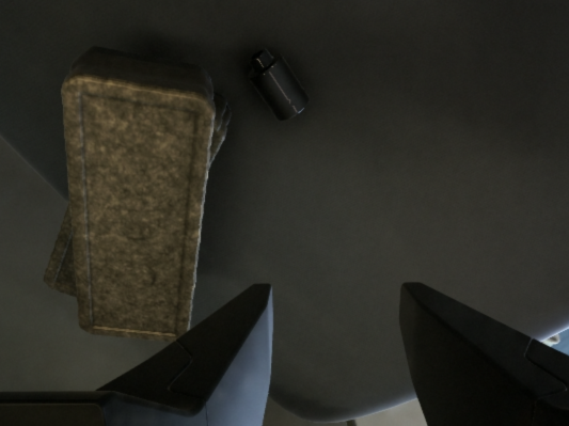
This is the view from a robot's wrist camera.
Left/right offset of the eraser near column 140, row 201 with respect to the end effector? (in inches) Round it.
3 inches left
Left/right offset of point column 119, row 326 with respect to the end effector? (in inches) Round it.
4 inches left
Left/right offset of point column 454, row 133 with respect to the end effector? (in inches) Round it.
3 inches right
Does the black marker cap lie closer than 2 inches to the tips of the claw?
no
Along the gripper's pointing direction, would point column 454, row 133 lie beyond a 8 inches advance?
no
